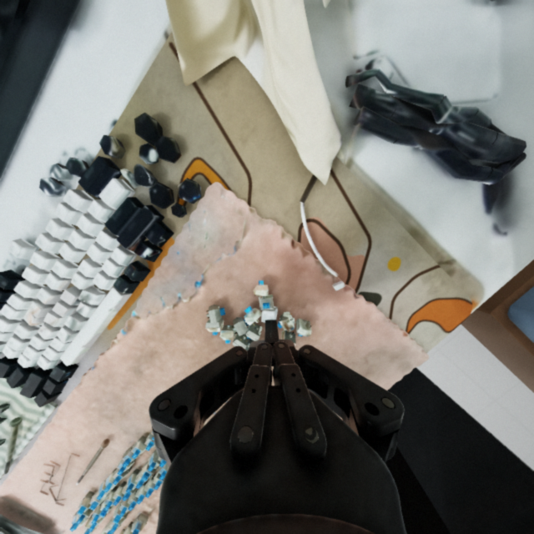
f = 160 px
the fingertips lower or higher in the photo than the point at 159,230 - lower
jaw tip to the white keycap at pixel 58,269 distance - 22.0 cm
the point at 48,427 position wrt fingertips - 28.0 cm to the left, 14.3 cm down and 0.9 cm forward
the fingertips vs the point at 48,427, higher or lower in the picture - higher
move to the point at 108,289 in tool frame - 17.1 cm to the left, 3.9 cm up and 1.1 cm forward
